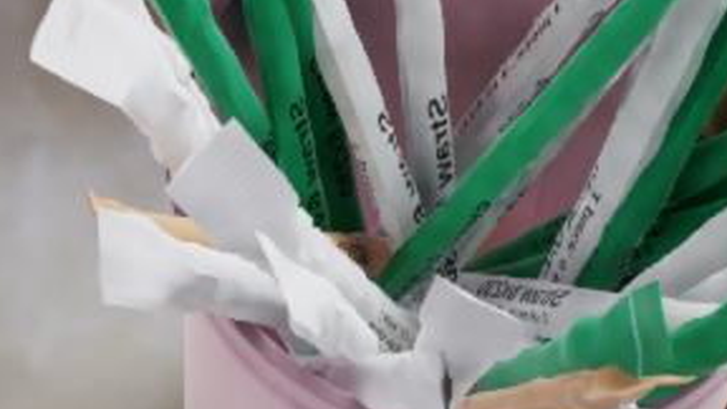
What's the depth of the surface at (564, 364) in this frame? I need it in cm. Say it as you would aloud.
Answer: thirty-eight centimetres
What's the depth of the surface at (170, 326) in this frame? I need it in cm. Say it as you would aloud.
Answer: fifty-eight centimetres
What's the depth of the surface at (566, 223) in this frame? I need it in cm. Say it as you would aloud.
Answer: forty-six centimetres
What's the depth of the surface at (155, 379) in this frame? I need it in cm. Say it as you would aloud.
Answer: fifty-eight centimetres
